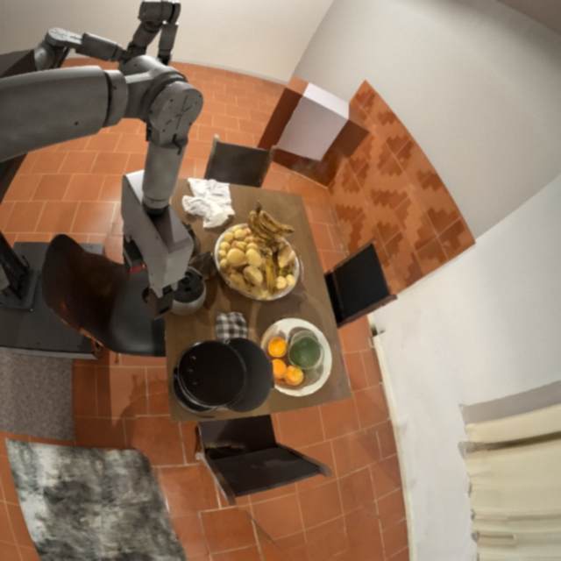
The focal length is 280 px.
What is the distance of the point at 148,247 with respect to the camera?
0.40 m

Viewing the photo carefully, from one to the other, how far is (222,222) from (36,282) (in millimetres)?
896

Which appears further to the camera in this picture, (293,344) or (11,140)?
(293,344)

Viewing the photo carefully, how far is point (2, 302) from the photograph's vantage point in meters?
0.77

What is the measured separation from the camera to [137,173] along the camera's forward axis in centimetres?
38.3

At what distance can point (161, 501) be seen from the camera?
1011 millimetres

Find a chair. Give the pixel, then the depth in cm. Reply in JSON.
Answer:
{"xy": [359, 272], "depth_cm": 128.4}

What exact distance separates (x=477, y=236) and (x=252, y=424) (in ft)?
4.87

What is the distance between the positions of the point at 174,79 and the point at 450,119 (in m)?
1.83

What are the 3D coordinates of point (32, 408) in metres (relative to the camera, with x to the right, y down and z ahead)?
(-1.309, 0.674, 0.939)

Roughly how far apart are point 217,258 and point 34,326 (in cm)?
86.4

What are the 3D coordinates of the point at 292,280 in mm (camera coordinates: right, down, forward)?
(42, 2, 981)

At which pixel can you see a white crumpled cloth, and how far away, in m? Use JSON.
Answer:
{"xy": [216, 203], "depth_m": 1.062}

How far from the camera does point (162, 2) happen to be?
0.42 m

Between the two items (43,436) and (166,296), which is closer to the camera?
(166,296)

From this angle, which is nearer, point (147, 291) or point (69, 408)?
point (147, 291)

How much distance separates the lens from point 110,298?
101.7 centimetres

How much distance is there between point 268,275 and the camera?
94.5 centimetres

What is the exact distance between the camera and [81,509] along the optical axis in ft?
2.61
